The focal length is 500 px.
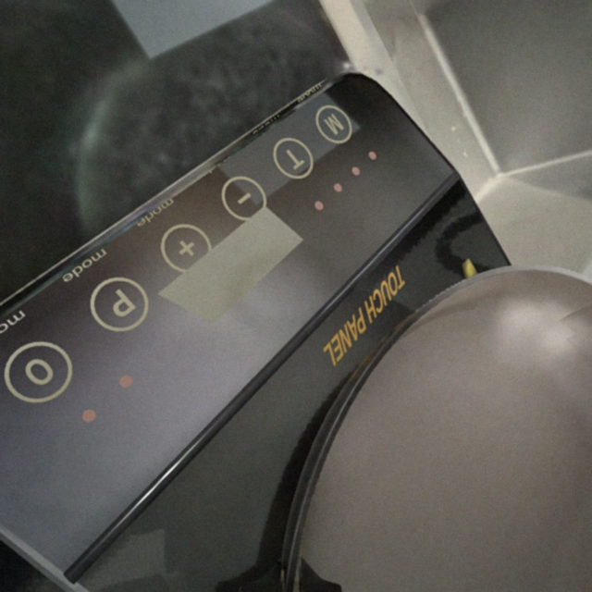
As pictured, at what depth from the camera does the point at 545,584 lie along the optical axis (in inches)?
9.70

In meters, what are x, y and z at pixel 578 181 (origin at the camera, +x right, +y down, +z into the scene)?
(0.344, -0.139, 0.607)

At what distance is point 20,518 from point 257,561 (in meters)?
0.089

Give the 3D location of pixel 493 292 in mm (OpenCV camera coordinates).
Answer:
(87, -1, 220)

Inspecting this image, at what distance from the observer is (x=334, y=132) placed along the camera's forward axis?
247 millimetres

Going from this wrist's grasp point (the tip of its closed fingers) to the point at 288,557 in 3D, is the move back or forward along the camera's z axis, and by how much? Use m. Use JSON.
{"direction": "back", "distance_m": 0.026}

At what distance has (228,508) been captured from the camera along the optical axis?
191mm

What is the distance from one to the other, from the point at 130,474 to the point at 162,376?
35 millimetres

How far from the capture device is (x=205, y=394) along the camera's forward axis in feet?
0.628

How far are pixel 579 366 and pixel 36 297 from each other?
0.842 ft

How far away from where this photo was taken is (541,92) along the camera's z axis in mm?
663

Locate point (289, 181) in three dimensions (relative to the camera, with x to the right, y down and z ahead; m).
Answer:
(-0.003, -0.052, 0.229)

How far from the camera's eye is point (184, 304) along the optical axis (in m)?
0.195

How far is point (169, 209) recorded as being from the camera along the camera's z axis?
20.2 cm

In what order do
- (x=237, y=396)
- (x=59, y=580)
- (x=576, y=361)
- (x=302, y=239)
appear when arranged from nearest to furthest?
(x=59, y=580), (x=237, y=396), (x=302, y=239), (x=576, y=361)

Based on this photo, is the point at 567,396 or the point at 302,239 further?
the point at 567,396

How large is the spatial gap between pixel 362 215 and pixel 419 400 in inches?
3.57

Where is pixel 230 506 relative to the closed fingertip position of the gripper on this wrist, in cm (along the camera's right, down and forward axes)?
(-2.4, -1.0, 1.7)

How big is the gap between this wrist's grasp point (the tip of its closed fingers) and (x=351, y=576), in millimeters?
38

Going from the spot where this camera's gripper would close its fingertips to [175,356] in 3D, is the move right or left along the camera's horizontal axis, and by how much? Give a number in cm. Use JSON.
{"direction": "left", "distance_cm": 4.5}

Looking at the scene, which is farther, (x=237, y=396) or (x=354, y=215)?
(x=354, y=215)

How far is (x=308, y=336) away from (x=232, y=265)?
0.145ft

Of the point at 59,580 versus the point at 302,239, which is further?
the point at 302,239

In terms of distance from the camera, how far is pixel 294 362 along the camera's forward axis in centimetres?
21.2

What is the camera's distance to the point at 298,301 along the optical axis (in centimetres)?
21.7

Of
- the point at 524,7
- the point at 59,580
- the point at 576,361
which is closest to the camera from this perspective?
the point at 59,580

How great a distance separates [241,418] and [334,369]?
0.161 feet
